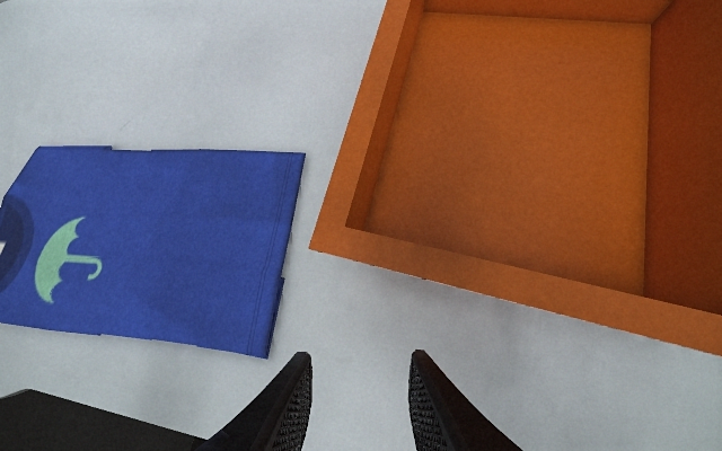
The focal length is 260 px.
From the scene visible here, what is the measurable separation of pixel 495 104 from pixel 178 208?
1.238 feet

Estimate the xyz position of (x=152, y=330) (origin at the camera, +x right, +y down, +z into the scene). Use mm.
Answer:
(-213, 108, 262)

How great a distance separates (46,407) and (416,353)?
5.600ft

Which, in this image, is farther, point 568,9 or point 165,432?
point 165,432

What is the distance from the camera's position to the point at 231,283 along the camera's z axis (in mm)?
263

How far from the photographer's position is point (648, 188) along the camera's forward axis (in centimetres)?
23.3

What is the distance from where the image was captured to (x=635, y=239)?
0.225m

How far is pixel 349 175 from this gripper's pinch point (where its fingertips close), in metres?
0.140

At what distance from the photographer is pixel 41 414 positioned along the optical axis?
3.319 ft

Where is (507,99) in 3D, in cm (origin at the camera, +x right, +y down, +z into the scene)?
(15.8, -13.6, 27.7)

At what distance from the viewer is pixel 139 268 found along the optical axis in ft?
0.928

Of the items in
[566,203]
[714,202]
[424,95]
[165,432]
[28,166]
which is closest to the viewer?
[714,202]

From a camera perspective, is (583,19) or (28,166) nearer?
(583,19)

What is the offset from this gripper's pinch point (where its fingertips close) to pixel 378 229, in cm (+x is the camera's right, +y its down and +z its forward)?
(1.8, -5.0, 16.7)

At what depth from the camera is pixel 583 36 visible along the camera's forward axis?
28.3 cm

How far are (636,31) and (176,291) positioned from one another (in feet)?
1.853

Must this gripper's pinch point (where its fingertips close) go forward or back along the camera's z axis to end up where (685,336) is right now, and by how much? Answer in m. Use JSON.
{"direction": "forward", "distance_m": 0.050}

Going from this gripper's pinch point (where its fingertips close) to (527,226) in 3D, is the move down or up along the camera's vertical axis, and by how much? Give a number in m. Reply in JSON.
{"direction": "up", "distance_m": 0.053}

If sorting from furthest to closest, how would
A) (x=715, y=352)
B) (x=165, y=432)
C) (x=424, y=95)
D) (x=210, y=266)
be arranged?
(x=165, y=432), (x=424, y=95), (x=210, y=266), (x=715, y=352)

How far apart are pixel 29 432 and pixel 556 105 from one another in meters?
1.908

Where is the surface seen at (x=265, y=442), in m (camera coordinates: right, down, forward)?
(-0.020, 0.045, 0.053)

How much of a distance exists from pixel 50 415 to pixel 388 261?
1.654 meters

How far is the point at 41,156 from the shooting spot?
349 millimetres

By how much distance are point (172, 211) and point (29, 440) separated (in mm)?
1522

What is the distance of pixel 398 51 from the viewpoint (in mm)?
235

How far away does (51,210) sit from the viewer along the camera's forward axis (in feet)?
1.057

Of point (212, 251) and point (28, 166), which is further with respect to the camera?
point (28, 166)
